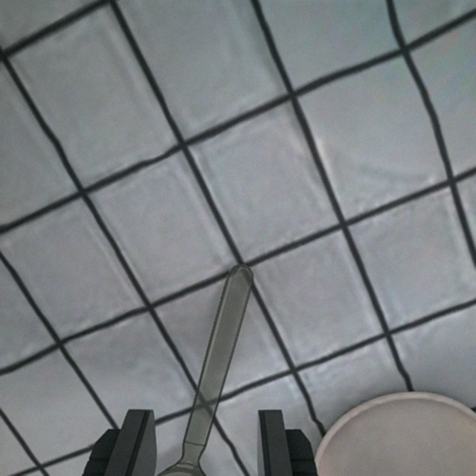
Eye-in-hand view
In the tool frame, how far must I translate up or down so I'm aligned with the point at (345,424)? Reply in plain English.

The gripper's vertical error to the point at (345,424), expressed in its own frame, is 2.7 cm down.

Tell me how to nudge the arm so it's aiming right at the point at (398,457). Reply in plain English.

Lining up the fingers on the point at (398,457) means moving them 6.4 cm to the right and 2.1 cm down.

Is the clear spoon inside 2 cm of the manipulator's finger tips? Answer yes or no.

No

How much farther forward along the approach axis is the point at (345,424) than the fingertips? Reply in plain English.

Along the gripper's pointing direction, the point at (345,424) lies ahead of the fingertips by 4.1 cm.

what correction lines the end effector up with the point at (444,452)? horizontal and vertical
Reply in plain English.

To point right at the point at (444,452), I need to shift 7.9 cm to the right and 1.8 cm down.

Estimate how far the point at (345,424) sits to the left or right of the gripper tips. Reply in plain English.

Laterally, the point at (345,424) lies away from the gripper tips by 5.2 cm to the right.

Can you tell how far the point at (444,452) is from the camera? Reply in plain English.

The point at (444,452) lies at roughly 14.8 cm from the camera.

